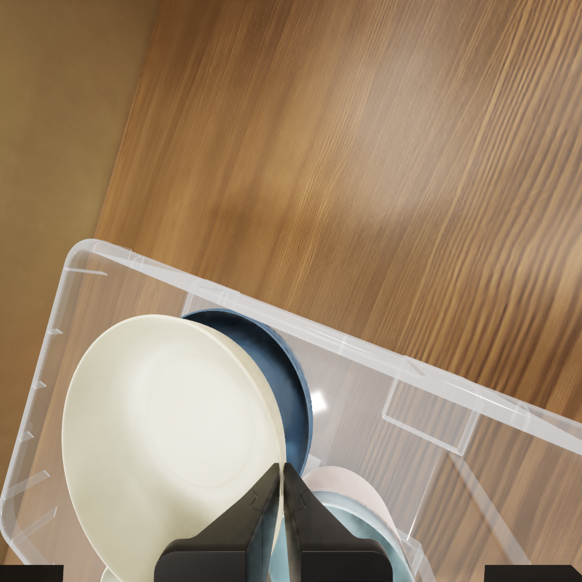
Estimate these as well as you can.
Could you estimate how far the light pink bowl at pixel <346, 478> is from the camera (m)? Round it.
About 0.20 m
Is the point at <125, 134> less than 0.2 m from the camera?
No
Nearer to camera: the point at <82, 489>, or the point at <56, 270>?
The point at <82, 489>
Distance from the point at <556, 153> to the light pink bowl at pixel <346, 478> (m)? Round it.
About 0.36 m
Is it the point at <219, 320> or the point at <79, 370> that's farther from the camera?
The point at <219, 320>
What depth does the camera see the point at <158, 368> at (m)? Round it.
About 0.21 m
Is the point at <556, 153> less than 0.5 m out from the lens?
Yes
